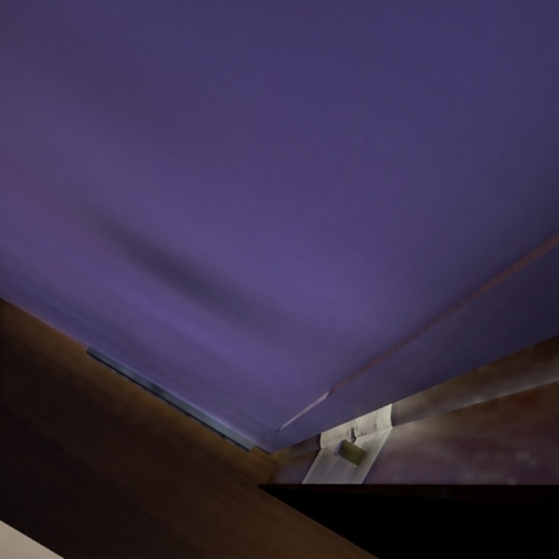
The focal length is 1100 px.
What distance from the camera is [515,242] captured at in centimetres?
27.9

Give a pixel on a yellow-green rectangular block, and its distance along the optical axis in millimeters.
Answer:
(344, 453), 766 millimeters

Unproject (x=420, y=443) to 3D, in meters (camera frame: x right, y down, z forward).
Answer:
(0.074, 0.086, 0.577)

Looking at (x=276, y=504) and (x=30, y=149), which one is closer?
(x=30, y=149)

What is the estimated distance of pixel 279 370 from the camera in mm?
758

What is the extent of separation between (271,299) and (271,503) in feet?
4.211

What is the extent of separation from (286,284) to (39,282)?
2.345 feet

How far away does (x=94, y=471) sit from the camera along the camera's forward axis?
5.760 feet

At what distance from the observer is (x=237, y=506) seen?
5.778 feet

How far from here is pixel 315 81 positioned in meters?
0.254

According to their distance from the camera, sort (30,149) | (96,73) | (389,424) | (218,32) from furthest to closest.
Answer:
(389,424), (30,149), (96,73), (218,32)

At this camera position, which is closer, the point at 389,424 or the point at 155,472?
the point at 389,424

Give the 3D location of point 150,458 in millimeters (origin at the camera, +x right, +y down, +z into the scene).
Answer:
(-207, 287, 1766)

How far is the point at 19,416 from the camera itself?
5.785 ft

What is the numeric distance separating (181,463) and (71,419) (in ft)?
0.624

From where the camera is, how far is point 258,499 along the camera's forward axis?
176.6cm

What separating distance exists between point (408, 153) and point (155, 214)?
0.246 metres

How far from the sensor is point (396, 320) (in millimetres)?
428
